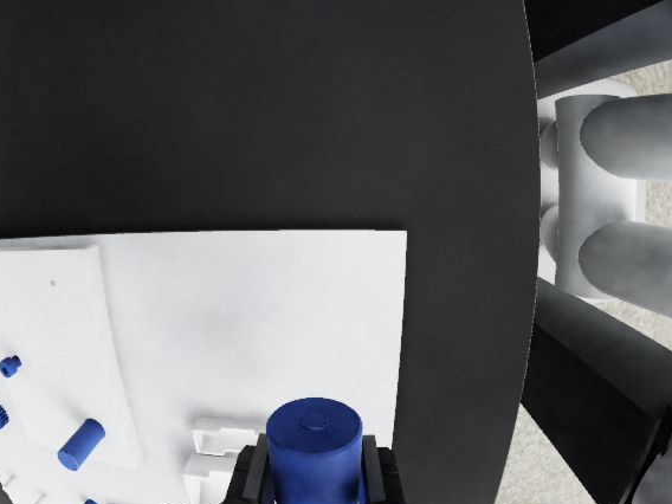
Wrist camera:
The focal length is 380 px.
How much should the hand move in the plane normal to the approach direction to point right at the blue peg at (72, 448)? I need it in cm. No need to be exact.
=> left by 14 centimetres, then down by 4 centimetres
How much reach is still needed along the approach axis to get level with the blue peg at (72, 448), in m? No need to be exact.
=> approximately 0.02 metres
